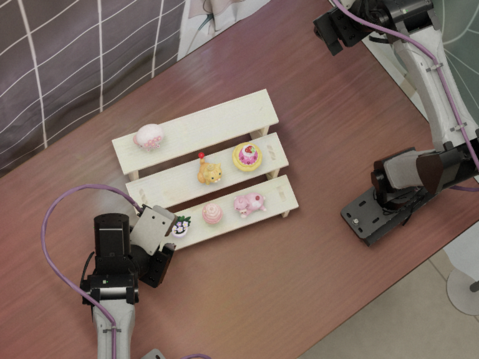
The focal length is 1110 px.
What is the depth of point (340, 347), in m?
2.785
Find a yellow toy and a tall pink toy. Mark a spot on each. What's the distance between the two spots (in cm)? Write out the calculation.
Yellow toy: pixel (246, 157), depth ≈ 196.8 cm
Tall pink toy: pixel (213, 212), depth ≈ 197.8 cm
Gap across the image ≈ 11.3 cm
Depth gap = 197.8 - 196.8 = 1.0 cm
Distance = √(gap across the image² + depth gap²) = √(11.3² + 1.0²) = 11.3 cm
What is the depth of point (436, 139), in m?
1.659
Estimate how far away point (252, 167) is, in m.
1.982
